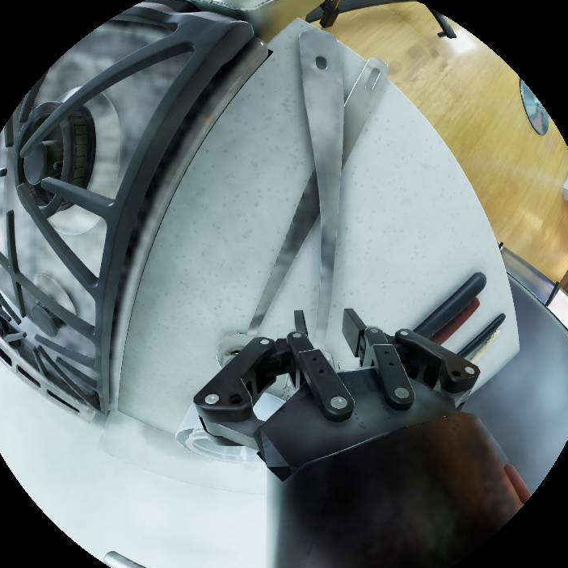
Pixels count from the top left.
Could you estimate how far the metal pasta server located at (328, 153) is from the camera? Report lengths in inches.
=> About 4.8 inches
Tell me the distance from the camera to the black-handled utensil located at (473, 290). Report lengths in inches.
=> About 6.7 inches
Give the depth of the metal ladle located at (284, 261) relative to the camera. Report lengths in inches.
=> About 6.6 inches
If I'm looking through this camera, how far away is the point at (433, 339)? Report lengths in inches.
=> About 8.4 inches
From the camera, how far is the point at (374, 258)? Report lengths in inches.
=> About 6.7 inches
how far the metal ladle located at (284, 261) from the metal pasta server located at (328, 153)
Report lengths in inches.
=> About 3.3 inches
